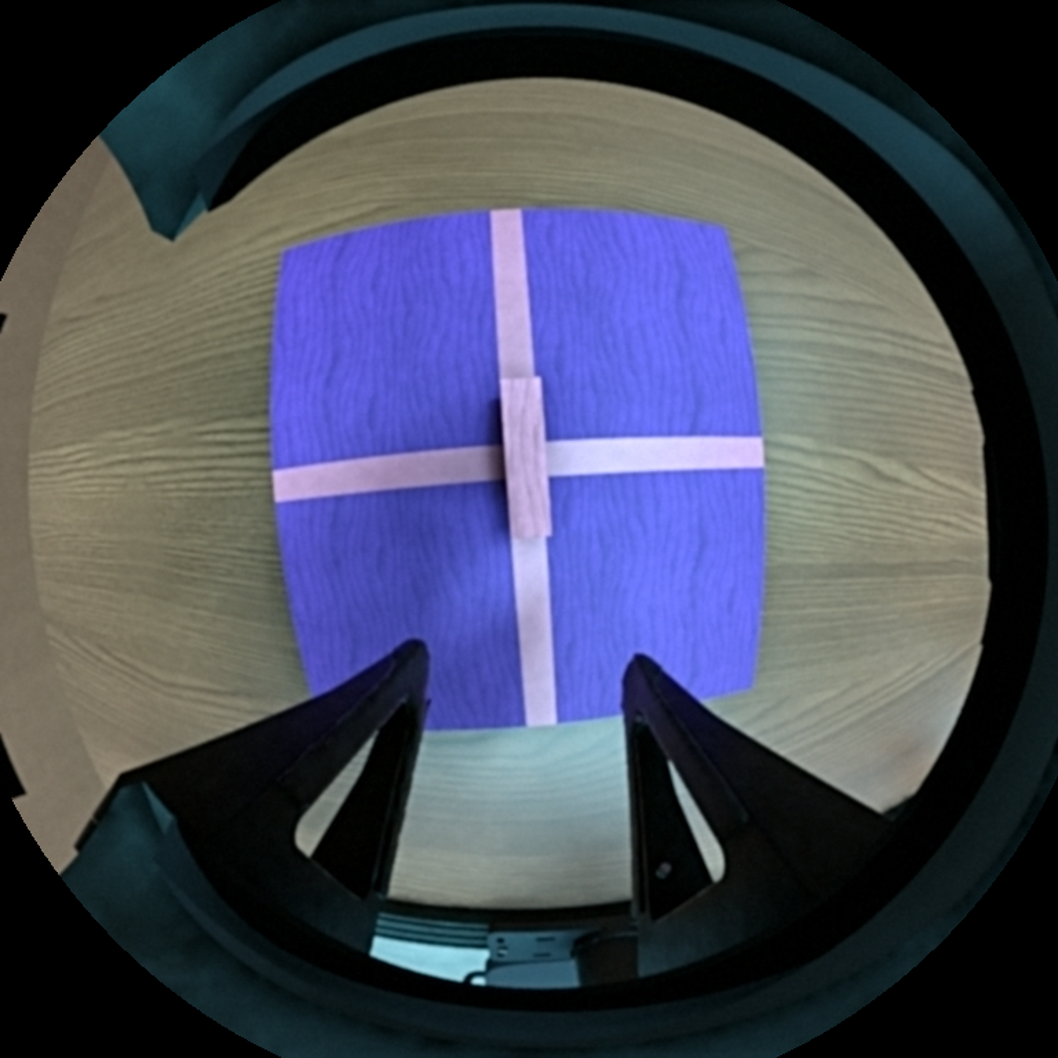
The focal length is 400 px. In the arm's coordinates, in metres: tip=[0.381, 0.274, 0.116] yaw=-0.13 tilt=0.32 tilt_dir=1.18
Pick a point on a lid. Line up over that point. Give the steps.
Lid: pixel (575, 391)
Spot straight below the gripper: (519, 590)
Offset right in the picture ≈ 0.019 m
Offset up in the picture ≈ 0.085 m
Picture right, in the arm's axes = (cos(yaw), sin(yaw)) = (cos(-0.13), sin(-0.13)) = (0.992, -0.130)
Picture up, in the arm's axes = (-sin(yaw), cos(yaw)) = (0.130, 0.992)
Move = offset right × picture right + offset up × picture up = 0.019 × (0.992, -0.130) + 0.085 × (0.130, 0.992) = (0.030, 0.082) m
Goal = tip + move = (0.381, 0.274) + (0.030, 0.082) = (0.411, 0.356) m
Length of the move = √(0.030² + 0.082²) = 0.087 m
Lined up already (within 0.02 m)? 0.087 ≥ 0.02, so no
